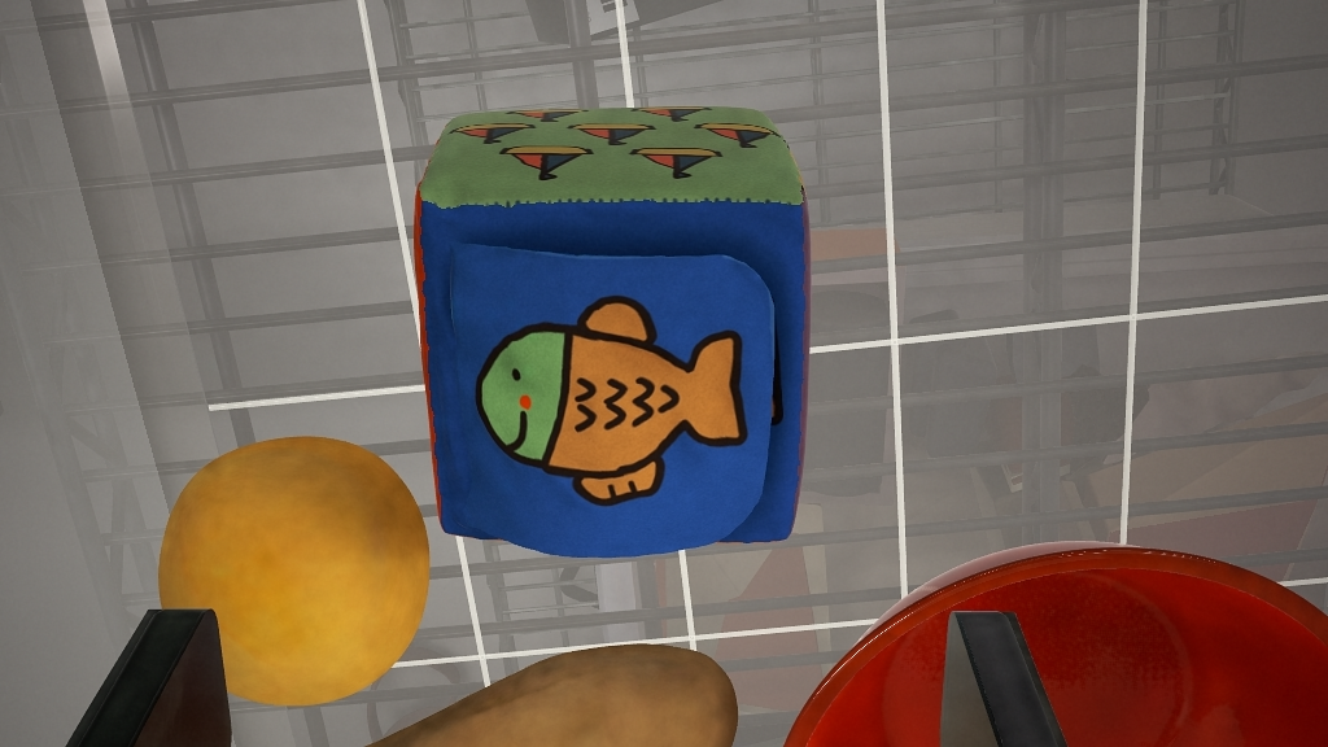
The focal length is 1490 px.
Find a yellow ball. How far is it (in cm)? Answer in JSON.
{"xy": [269, 562], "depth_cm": 34.3}
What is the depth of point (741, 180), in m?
0.291
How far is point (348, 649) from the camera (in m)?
0.351
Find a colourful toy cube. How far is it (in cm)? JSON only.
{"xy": [551, 289], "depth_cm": 28.4}
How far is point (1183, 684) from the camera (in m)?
0.425
